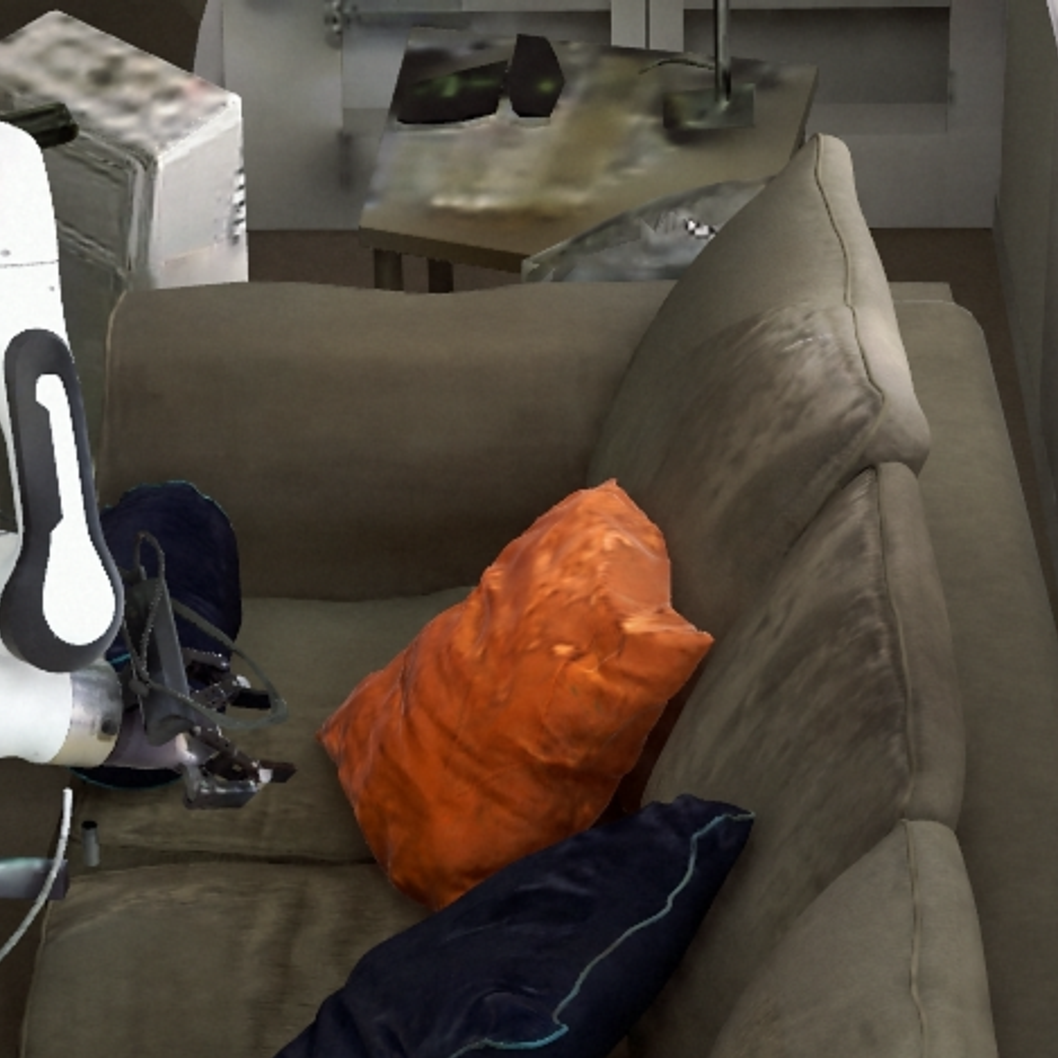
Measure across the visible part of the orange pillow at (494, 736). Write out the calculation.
Real size: about 38.6 cm
Edge pixels: (372, 851), (669, 573)
Apparent size = sqrt((669 - 372)^2 + (851 - 573)^2) = 407 px
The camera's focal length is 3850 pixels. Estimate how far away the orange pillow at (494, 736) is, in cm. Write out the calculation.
Distance = focal length * real size / apparent size = 3850 * 38.6 / 407 = 365.1 cm
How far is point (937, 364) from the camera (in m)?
3.98
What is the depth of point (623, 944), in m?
3.03
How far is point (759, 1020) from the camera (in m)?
2.85
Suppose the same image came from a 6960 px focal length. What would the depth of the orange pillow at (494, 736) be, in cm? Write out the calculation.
Distance = focal length * real size / apparent size = 6960 * 38.6 / 407 = 660.1 cm
